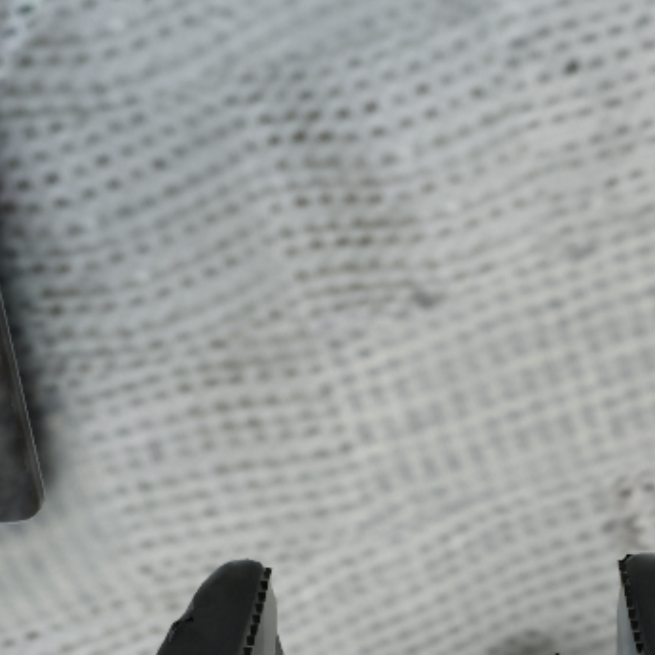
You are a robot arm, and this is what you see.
Input: How big is the sideways gap from the hand to the thin dark bar @ (4, 433), and which way?
Output: 7.4 centimeters to the left
Input: Check: the spot at (526, 559) lies to the left of the end effector? True or false?
Output: False
Input: Measured only along the gripper's pointing direction, how far away from the fingertips is the thin dark bar @ (4, 433)?
Output: Approx. 8.3 centimeters
